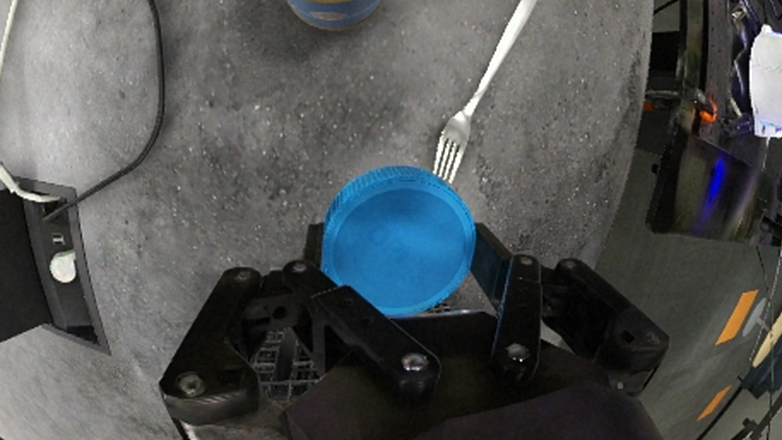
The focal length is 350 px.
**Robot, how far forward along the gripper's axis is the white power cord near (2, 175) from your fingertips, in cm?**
Roughly 9.2 cm ahead of the tips.

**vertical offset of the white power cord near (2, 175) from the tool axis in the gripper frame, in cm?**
The gripper's vertical error to the white power cord near (2, 175), expressed in its own frame, is 1.3 cm up.

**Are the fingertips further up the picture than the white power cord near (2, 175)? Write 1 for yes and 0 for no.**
0.

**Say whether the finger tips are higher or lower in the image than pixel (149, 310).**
The finger tips are higher in the image.

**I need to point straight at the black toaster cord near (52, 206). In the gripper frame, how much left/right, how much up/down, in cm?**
You'd move 34.6 cm to the left and 3.3 cm down.

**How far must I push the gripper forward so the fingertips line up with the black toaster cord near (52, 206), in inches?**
Roughly 4.9 in.

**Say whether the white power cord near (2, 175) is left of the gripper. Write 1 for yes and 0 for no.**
1

